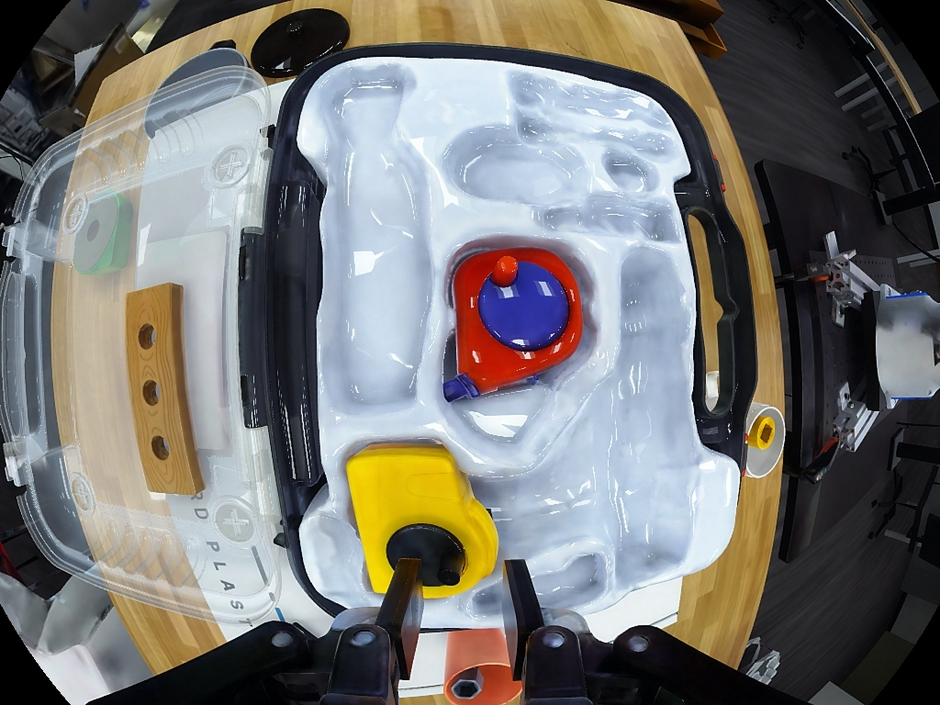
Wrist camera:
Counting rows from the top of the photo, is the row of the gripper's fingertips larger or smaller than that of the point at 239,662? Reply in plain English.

The row number is smaller for the gripper's fingertips.

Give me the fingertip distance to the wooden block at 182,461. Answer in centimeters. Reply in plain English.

The wooden block is located 15.7 cm from the end effector's fingertips.

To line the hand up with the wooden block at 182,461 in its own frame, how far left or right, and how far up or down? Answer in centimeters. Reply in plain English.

In the tool frame, pointing the fingers straight at the wooden block at 182,461 calls for a shift of 15.1 cm left and 2.0 cm up.

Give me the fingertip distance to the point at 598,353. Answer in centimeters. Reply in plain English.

The point at 598,353 is located 9.9 cm from the end effector's fingertips.

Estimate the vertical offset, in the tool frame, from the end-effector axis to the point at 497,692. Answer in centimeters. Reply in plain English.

In the gripper's own frame, the vertical correction needed to align with the point at 497,692 is 10.2 cm down.

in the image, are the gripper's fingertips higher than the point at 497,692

Yes.

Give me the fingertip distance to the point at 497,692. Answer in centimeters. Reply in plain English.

The point at 497,692 is located 10.7 cm from the end effector's fingertips.

